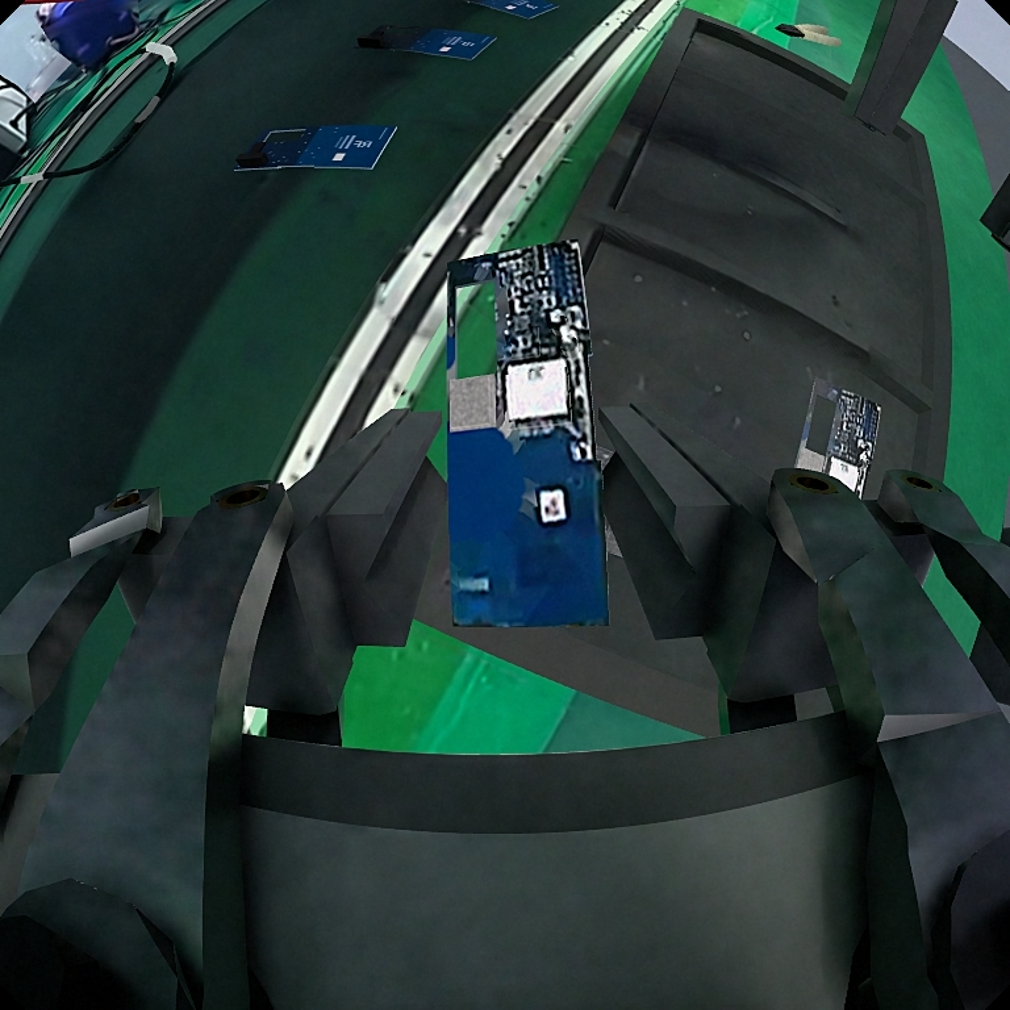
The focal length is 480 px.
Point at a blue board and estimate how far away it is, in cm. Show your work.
Location: (506, 563)
Edge pixels: (447, 438), (594, 432)
Apparent span = sqrt((594 - 447)^2 + (438 - 432)^2) = 147 px
Actual span ≈ 3.6 cm
Depth = focal length * actual span / apparent span = 480 * 3.6 / 147 = 11.8 cm
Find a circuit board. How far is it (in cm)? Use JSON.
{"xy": [852, 424], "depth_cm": 17.6}
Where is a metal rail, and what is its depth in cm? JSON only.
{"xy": [396, 342], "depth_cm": 19.5}
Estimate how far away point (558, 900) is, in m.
0.02
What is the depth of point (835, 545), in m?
0.04
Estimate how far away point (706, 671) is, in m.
0.17
